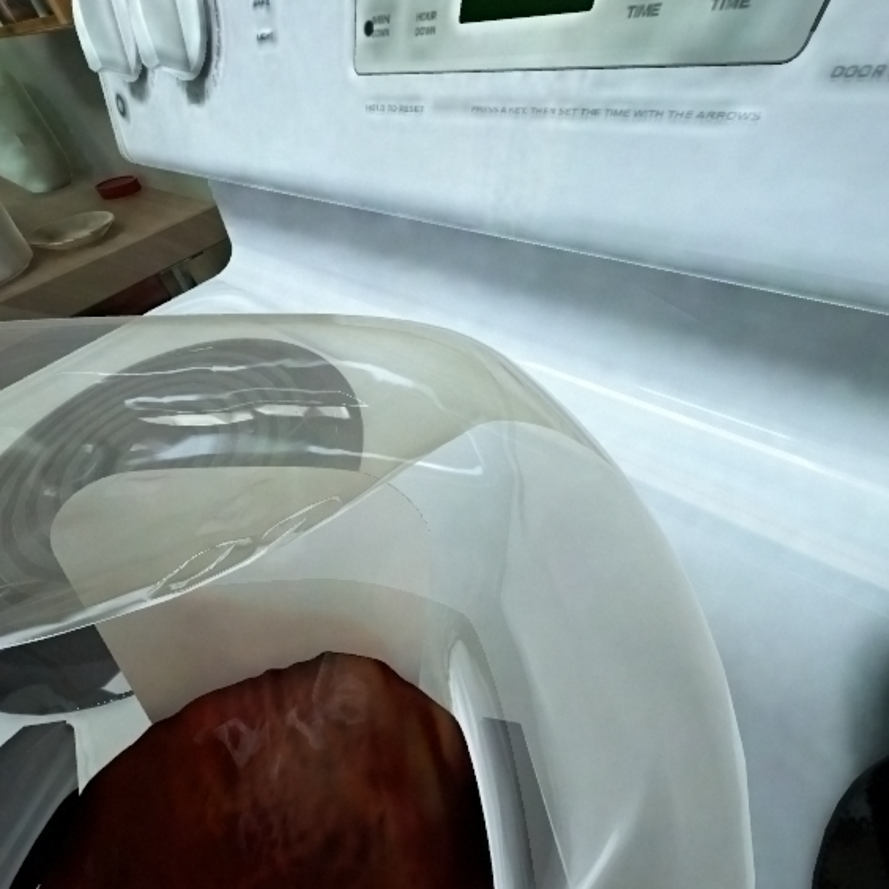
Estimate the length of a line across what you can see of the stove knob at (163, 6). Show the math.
Actual size ≈ 3.5 cm
Edges: (129, 6), (202, 6)
Size in the image = 202 - 129 = 73 px
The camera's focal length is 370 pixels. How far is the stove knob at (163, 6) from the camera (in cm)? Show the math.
Depth = focal length · actual size / size in the image = 370 · 3.5 / 73 = 17.7 cm
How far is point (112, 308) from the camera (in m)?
0.529
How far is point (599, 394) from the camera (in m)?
0.218
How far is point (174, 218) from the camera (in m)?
0.524
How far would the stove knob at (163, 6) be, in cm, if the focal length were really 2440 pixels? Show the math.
Depth = focal length · actual size / size in the image = 2440 · 3.5 / 73 = 117.0 cm
